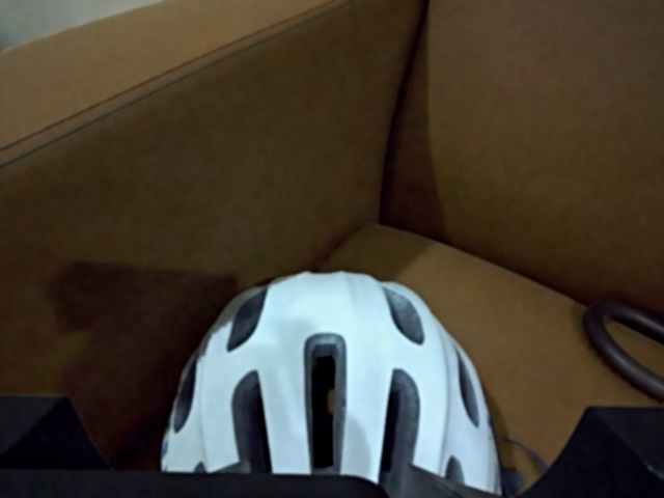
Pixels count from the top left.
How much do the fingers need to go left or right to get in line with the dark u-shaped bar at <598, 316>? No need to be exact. The left/right gap between the gripper fingers and the dark u-shaped bar at <598, 316> measures 26 cm right.
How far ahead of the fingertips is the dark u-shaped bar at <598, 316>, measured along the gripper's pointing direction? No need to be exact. Depth-wise, along the approach, the dark u-shaped bar at <598, 316> lies in front of the fingers by 21 cm.
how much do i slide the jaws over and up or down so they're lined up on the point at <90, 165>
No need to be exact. The gripper is lined up with the point at <90, 165> once it moves 10 cm left and 11 cm up.
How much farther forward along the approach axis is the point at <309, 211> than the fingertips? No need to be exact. Ignoring sideways offset, the point at <309, 211> is ahead of the fingertips along the gripper's axis by 25 cm.
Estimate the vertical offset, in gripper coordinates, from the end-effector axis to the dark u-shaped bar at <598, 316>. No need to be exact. The gripper's vertical error to the dark u-shaped bar at <598, 316>, expressed in its own frame, is 6 cm down.
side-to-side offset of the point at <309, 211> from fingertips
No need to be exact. The left-right offset of the point at <309, 211> with respect to the end effector is 2 cm left.
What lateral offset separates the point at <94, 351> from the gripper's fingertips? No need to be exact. Laterally, the point at <94, 351> lies away from the gripper tips by 14 cm left.
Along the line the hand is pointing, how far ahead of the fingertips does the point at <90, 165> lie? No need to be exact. The point at <90, 165> lies ahead of the gripper tips, along the gripper axis, by 6 cm.
